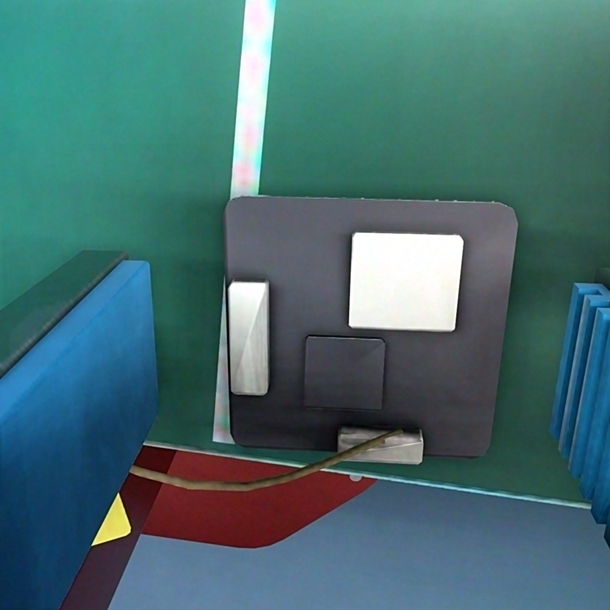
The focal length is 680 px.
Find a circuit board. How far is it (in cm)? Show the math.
Pixel: (315, 303)
Opposite edges: (320, 469), (327, 196)
Apparent size = √((327 − 320)² + (469 − 196)²) = 273 px
Actual size ≈ 3.6 cm
Depth = focal length × actual size / apparent size = 680 × 3.6 / 273 = 9.0 cm
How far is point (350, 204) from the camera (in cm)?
8.8
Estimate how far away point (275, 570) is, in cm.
115.0
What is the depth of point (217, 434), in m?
0.133
